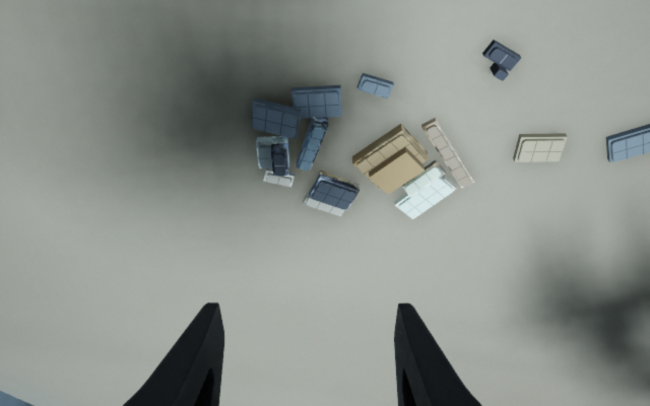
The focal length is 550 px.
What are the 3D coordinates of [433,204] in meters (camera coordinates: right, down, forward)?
(0.061, 0.001, 0.307)

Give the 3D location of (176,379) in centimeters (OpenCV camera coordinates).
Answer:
(-2.8, 3.3, 10.3)

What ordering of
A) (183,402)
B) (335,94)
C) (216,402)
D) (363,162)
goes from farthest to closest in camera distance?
(363,162) > (335,94) > (216,402) > (183,402)

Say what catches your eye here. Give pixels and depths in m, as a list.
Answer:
- pale flat tile (439, 185): 0.298 m
- blue-grey plate (616, 152): 0.284 m
- blue-grey rectangular block (314, 105): 0.264 m
- dark grey block (343, 192): 0.297 m
- small beige-grey plate (541, 147): 0.282 m

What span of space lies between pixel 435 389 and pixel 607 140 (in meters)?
0.231

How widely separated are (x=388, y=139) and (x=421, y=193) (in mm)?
43

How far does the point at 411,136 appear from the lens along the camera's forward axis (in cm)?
28.1

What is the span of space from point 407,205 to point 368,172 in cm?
3.6

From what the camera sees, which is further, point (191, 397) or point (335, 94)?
point (335, 94)

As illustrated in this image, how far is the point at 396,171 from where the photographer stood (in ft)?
0.922

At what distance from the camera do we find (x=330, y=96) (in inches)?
10.28

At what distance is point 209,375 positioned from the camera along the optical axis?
0.126 m

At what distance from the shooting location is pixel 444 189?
30.0cm

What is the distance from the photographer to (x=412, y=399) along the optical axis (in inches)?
4.87

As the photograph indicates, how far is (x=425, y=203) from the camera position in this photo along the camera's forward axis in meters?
0.307

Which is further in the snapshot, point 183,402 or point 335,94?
point 335,94

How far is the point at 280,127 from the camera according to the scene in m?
0.268
